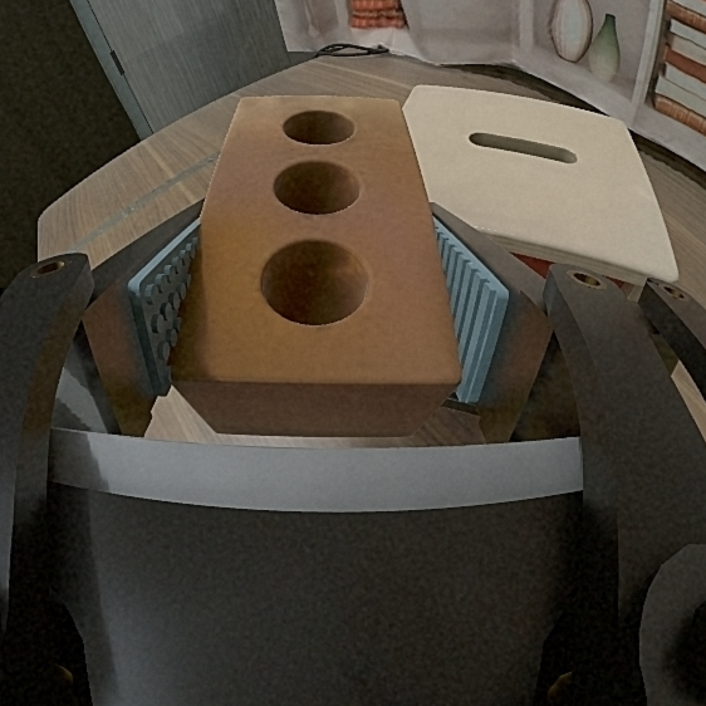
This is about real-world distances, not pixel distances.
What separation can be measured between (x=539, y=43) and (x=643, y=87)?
158 millimetres

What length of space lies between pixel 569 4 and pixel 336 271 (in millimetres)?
513

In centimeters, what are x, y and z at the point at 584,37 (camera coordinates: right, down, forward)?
(29.0, -37.2, 29.6)

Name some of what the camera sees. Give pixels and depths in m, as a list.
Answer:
- brown block [332,312]: 0.102 m

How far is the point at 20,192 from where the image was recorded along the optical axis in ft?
3.780

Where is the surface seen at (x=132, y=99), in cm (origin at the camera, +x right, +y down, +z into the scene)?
(-97.1, -114.7, 127.7)

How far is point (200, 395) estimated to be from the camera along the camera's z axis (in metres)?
0.069

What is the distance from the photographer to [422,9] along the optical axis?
424 millimetres

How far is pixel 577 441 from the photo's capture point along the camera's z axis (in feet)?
0.088

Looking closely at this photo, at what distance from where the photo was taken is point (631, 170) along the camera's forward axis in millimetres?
155

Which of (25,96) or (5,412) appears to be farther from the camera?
(25,96)

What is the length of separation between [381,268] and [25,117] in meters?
1.853

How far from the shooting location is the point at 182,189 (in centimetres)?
39.3

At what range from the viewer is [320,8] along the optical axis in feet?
1.807

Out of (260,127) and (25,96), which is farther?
(25,96)

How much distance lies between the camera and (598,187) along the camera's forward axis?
15.0 cm

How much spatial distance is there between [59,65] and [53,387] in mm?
1851

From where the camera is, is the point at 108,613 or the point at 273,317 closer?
the point at 108,613
